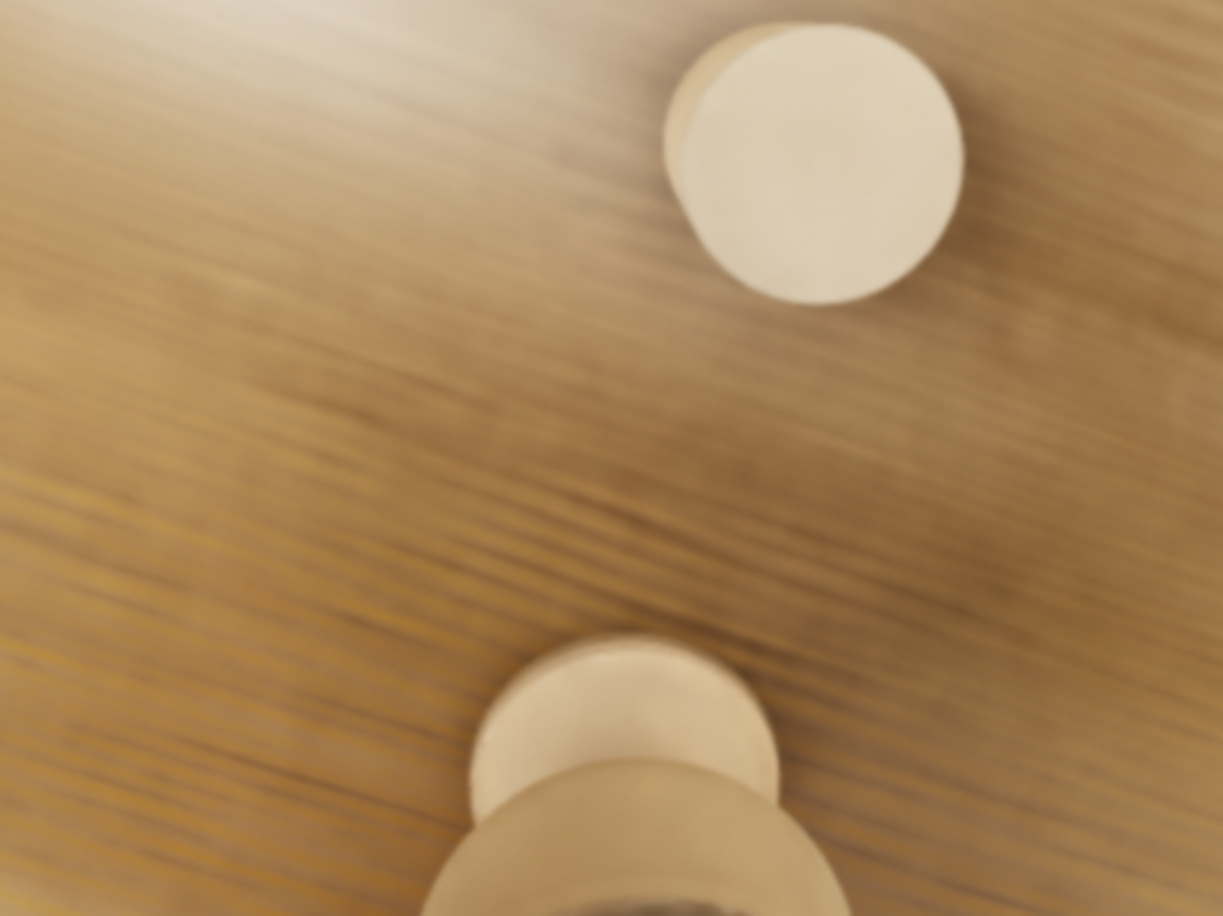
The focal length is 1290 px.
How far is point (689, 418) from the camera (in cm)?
16.8
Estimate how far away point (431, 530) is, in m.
0.169
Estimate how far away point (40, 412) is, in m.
0.164
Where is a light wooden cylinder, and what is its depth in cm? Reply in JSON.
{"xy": [845, 118], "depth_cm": 13.1}
